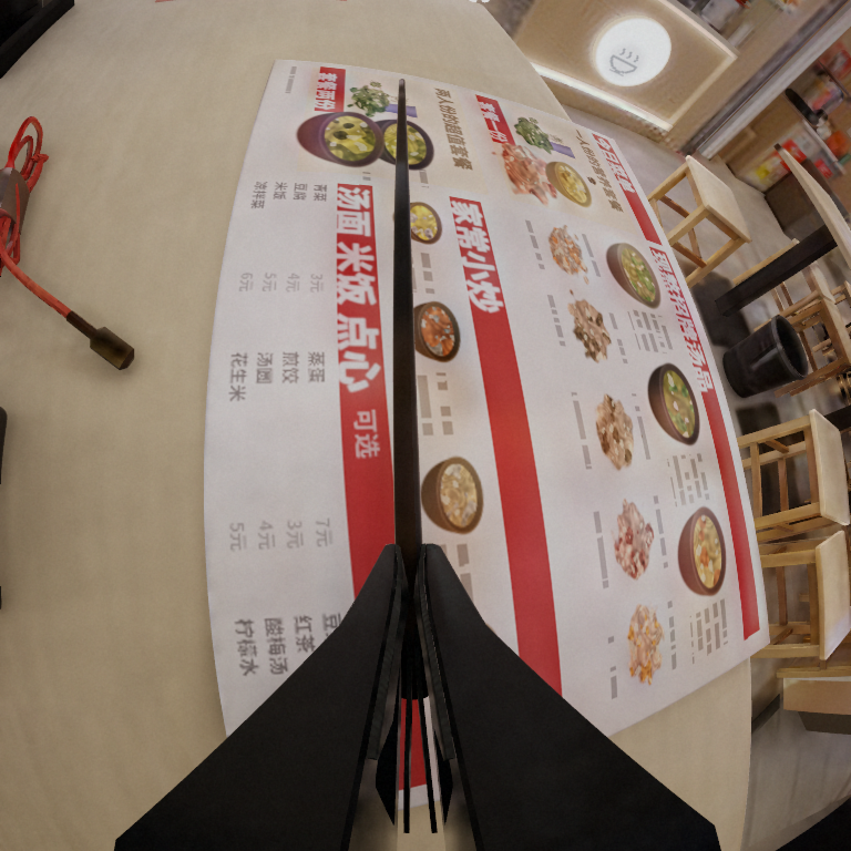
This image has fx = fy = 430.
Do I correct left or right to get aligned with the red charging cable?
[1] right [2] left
[2] left

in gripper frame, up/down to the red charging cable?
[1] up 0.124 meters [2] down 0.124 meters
[1] up 0.124 meters

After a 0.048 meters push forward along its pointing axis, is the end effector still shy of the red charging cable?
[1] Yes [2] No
[1] Yes

